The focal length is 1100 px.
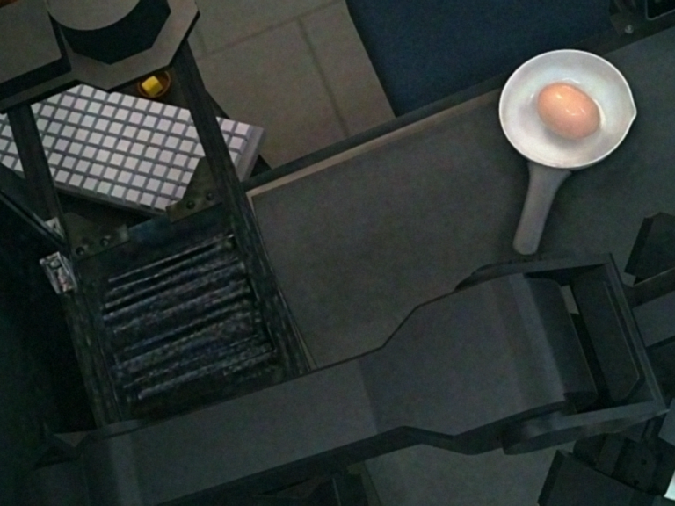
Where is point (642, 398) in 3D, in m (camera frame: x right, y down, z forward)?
(0.132, 0.063, 0.473)

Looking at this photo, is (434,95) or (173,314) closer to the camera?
(173,314)

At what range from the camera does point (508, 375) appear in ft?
1.470

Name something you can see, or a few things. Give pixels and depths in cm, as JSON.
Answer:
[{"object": "egg", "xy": [567, 111], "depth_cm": 94.5}]

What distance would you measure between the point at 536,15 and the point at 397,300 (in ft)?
1.803

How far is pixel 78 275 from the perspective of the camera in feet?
3.335

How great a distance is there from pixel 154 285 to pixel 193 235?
5.8cm

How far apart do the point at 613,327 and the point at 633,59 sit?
58.2 centimetres

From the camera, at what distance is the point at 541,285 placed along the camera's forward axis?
46.6 centimetres

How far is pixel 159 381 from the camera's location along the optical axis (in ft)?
3.197

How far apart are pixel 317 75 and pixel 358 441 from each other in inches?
59.65

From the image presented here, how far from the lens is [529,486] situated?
0.886 m

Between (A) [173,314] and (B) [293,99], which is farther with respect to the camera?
(B) [293,99]

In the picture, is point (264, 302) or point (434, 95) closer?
point (264, 302)

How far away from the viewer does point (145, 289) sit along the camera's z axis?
1.007 meters

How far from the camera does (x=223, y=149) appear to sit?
102.0 cm

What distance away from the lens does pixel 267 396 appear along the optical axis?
0.485 metres

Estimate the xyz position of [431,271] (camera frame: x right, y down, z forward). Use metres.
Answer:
(0.083, 0.016, 0.964)
